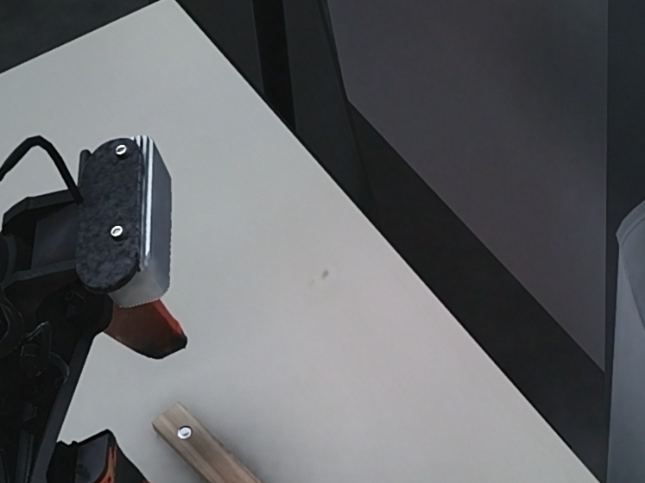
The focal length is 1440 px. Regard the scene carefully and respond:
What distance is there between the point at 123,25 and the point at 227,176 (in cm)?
16.2

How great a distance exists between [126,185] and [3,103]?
36.8cm

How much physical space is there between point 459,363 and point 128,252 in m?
0.254

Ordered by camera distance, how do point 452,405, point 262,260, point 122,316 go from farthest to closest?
point 262,260
point 452,405
point 122,316

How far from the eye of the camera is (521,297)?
5.626 feet

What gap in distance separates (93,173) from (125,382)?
206 millimetres

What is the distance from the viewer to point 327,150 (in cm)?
131.8

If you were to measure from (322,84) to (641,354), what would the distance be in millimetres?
357

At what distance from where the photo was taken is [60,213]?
1.905ft

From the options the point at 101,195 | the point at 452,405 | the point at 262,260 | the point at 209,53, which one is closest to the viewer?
the point at 101,195

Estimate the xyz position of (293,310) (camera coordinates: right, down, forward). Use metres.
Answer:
(-0.016, 0.038, 0.783)

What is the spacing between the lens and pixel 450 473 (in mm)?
706

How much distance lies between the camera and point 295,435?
73.1cm

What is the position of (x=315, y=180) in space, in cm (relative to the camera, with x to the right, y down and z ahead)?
(-0.4, -3.6, 84.4)

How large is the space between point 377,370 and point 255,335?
2.81 inches

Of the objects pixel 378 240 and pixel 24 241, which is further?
pixel 378 240

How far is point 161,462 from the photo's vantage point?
2.389 ft

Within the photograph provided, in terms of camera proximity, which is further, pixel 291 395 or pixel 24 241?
pixel 291 395

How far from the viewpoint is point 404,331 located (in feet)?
2.513

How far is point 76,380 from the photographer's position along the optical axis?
593mm

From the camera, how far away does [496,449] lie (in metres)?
0.713

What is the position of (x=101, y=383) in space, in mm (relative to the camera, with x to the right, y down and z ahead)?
(-118, 76, 765)
